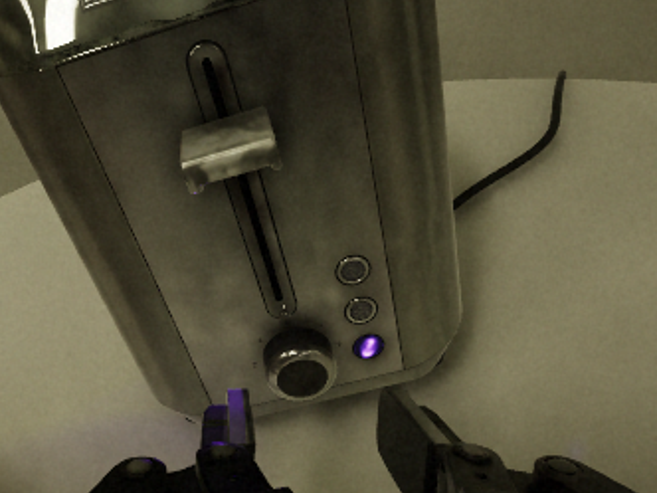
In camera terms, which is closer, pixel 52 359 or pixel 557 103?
pixel 52 359

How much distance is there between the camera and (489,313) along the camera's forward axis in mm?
264

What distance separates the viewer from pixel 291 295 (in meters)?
0.184

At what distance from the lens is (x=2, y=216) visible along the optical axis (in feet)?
1.505

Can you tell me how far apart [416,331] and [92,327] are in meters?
0.210

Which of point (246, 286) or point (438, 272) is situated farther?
point (438, 272)

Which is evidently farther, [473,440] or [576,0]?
[576,0]

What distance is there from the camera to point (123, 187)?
0.154m

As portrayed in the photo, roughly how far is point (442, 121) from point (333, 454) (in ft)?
0.448

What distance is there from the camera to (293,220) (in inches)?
6.72

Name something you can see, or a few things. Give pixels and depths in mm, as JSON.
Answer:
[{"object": "black power cord", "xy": [555, 115], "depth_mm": 375}]

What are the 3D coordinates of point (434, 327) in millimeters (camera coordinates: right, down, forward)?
(40, 33, 210)

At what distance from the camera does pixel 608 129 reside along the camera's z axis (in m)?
0.376

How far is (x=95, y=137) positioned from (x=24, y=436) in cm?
18.9

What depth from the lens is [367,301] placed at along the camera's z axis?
0.191m

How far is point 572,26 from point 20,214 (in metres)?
0.575

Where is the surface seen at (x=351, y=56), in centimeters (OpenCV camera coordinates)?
(0.5, -5.2, 15.0)

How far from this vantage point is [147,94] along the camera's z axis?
143 millimetres
